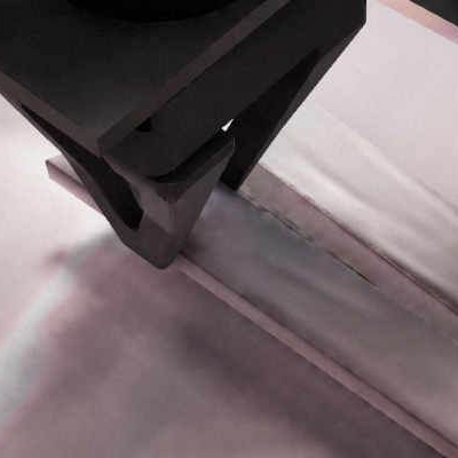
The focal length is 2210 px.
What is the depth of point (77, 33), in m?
0.451
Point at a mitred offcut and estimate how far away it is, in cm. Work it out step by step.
Position in the image: (370, 361)
Edge pixels: (360, 396), (416, 313)
Size in pixels = √((416 − 360)² + (396 − 313)²) = 100 px
Real size ≈ 2.4 cm
Depth = focal length × real size ÷ size in pixels = 2210 × 2.4 ÷ 100 = 53.0 cm
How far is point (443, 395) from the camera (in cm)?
50.7
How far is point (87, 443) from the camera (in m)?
0.537
